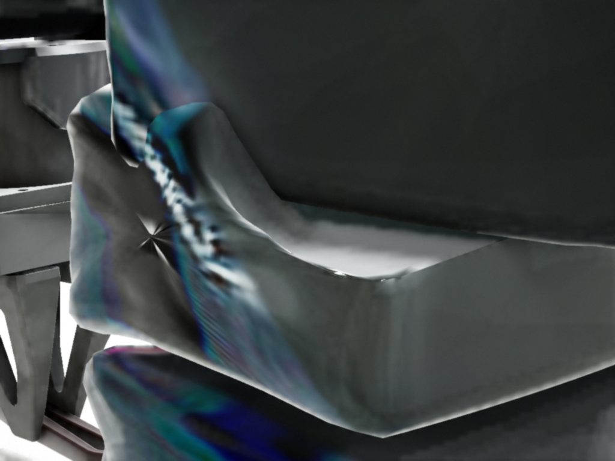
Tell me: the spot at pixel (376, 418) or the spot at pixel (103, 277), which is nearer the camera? the spot at pixel (376, 418)
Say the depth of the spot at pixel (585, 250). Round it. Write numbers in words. thirty-six centimetres
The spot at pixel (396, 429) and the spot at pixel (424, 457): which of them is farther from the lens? the spot at pixel (424, 457)
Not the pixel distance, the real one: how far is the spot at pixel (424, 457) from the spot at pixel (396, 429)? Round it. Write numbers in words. six centimetres
